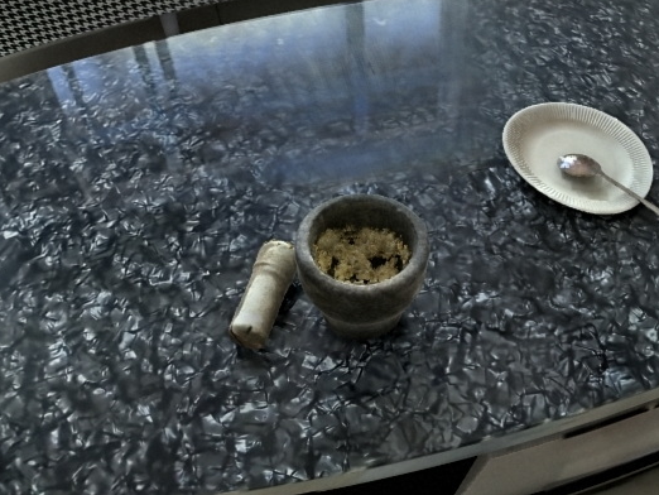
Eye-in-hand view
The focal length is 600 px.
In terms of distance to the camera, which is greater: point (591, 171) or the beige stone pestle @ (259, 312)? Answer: point (591, 171)
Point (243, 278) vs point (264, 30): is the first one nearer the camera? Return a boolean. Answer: true
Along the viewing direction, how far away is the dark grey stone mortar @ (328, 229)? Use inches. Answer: around 20.3 inches
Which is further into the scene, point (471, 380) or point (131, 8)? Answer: point (131, 8)
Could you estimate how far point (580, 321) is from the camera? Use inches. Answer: around 21.0 inches
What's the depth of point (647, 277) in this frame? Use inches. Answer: around 22.1 inches
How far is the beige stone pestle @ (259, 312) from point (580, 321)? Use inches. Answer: around 11.7 inches
